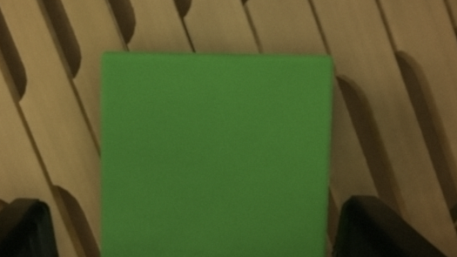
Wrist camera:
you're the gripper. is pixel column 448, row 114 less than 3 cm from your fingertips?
no
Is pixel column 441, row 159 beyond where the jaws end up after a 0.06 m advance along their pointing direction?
no
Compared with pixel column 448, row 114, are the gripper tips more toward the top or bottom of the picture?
bottom
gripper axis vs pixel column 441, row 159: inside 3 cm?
no
